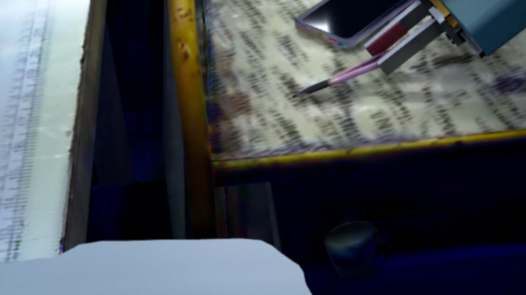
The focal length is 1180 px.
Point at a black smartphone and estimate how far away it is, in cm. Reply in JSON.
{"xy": [347, 20], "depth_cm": 118.7}
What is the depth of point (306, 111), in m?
1.094
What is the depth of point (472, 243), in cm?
121.2
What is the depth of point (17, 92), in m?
0.753
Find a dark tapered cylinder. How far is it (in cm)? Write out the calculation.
Pixel: (343, 251)
Endpoints: (331, 259), (377, 238)
Size in pixels = sqrt((377 - 331)**2 + (259 - 238)**2) = 51 px
True size ~ 5.0 cm
Depth = focal length * true size / size in pixels = 1180 * 5.0 / 51 = 115.7 cm
